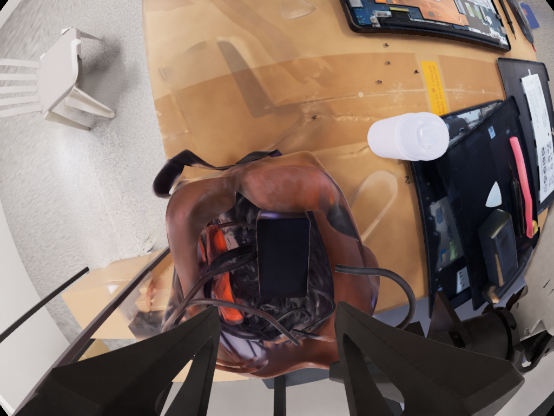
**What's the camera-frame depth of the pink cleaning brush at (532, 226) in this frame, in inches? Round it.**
9 inches.

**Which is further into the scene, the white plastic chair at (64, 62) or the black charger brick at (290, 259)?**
The white plastic chair.

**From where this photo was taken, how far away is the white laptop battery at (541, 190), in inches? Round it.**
9 inches.

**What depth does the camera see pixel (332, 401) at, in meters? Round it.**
1.31 meters.

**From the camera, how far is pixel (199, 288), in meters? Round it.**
0.14 meters.

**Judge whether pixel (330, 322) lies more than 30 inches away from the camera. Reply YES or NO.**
NO.

